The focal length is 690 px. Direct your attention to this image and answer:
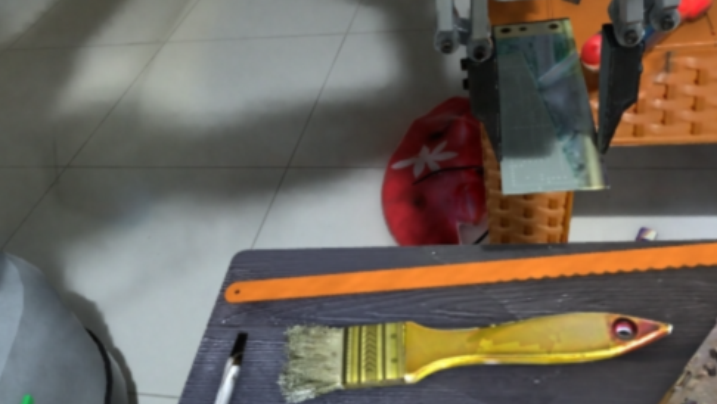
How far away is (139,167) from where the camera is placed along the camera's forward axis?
120.2 cm

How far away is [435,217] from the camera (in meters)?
0.93

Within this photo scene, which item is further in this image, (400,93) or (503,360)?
(400,93)

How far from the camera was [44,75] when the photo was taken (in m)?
1.52

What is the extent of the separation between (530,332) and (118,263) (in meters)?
0.81

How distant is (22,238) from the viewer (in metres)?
1.11

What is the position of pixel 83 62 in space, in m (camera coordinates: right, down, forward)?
(-0.605, -0.307, 1.539)

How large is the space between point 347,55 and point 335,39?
0.252 ft

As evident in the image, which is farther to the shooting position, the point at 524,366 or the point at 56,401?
the point at 56,401

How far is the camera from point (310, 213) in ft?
3.39

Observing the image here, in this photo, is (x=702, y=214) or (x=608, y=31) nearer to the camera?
(x=608, y=31)

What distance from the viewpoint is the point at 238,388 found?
368 mm

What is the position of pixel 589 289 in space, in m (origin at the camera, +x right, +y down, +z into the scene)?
(0.126, 0.048, 0.373)

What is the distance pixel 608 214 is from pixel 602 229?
1.17 inches

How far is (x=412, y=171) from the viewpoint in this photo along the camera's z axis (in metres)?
1.00

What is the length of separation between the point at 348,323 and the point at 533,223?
1.134 ft

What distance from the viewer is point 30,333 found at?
62.6cm

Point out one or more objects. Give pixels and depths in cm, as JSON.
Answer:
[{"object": "orange hacksaw blade", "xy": [475, 276], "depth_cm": 39.2}, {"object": "yellow handled paint brush", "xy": [518, 342], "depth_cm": 34.6}]
